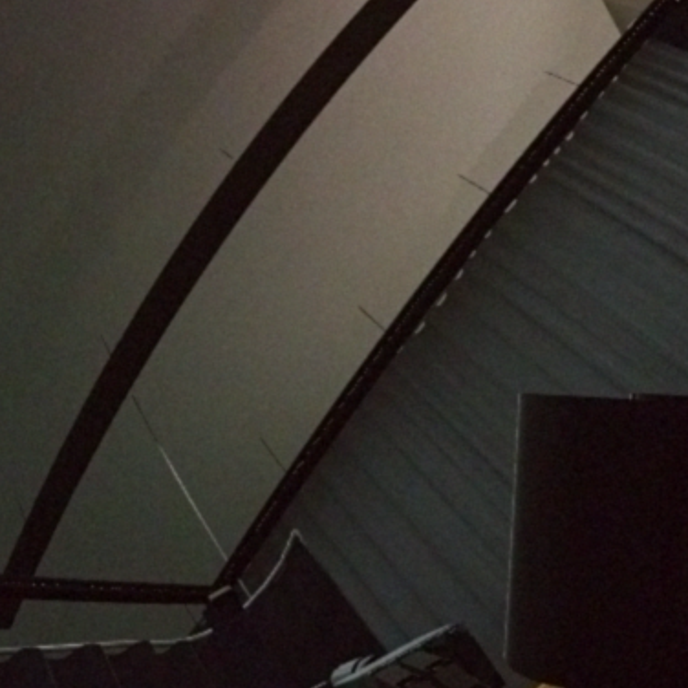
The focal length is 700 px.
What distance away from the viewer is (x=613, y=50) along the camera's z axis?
5.034 ft

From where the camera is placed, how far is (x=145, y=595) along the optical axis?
1.67 m

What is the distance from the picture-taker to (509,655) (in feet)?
0.14

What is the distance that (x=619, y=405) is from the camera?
40mm

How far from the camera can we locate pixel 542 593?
0.04 m

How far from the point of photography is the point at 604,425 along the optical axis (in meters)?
0.04

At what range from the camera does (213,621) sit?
71.20 inches

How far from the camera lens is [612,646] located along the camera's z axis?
39 mm

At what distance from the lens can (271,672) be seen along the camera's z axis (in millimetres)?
1648
